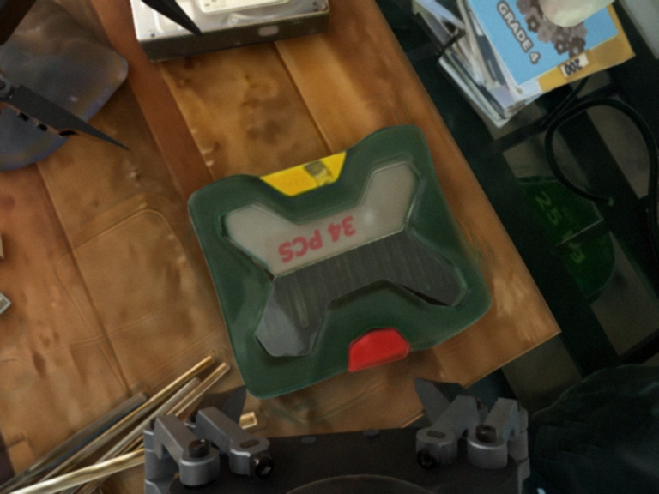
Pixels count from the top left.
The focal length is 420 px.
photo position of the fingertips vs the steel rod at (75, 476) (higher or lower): Higher
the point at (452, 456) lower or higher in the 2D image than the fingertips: Lower
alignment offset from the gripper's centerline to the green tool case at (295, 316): Left by 0.8 inches; up by 1.2 inches
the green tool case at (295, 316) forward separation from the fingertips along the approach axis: 1.8 inches
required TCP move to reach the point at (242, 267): Left by 2.2 inches; up by 2.4 inches; forward by 1.8 inches
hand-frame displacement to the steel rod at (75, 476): Left by 6.4 inches; down by 2.8 inches; forward by 1.9 inches
